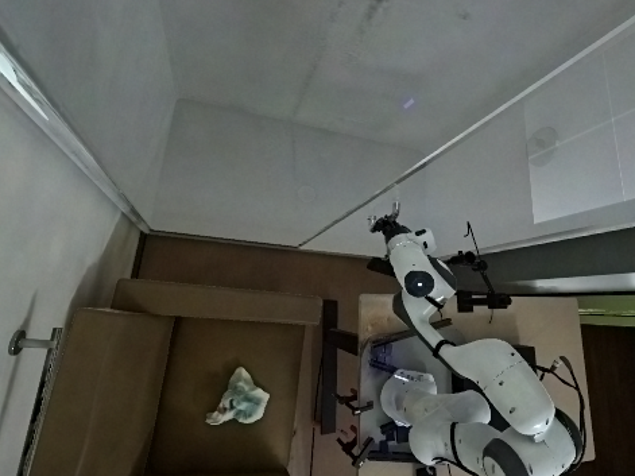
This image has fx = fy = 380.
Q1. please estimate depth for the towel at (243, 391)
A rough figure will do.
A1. about 1.5 metres

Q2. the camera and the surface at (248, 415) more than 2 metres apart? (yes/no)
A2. no

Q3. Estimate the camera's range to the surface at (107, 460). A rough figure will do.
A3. about 1.2 metres

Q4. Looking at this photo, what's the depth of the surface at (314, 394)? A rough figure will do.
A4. about 2.1 metres

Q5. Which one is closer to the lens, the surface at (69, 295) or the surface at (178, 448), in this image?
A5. the surface at (69, 295)

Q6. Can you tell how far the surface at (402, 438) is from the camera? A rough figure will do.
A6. about 1.4 metres

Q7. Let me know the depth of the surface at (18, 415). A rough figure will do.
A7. about 1.0 metres

